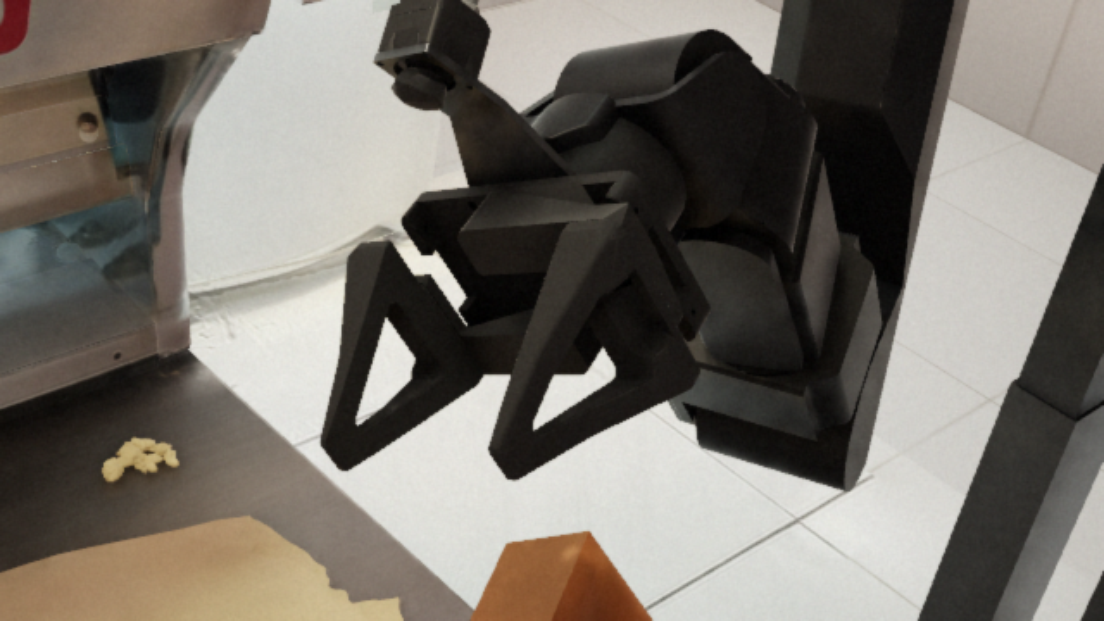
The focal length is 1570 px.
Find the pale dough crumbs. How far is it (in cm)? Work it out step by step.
Pixel: (118, 466)
Opposite edges: (103, 463), (170, 449)
Span in pixels = √((170 - 103)² + (463 - 449)²) = 68 px
Actual span ≈ 3.5 cm
Distance from the camera = focal length × actual span / span in pixels = 1570 × 3.5 / 68 = 80.8 cm
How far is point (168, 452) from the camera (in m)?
0.825
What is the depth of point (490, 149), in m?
0.533
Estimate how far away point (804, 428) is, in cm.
79.3
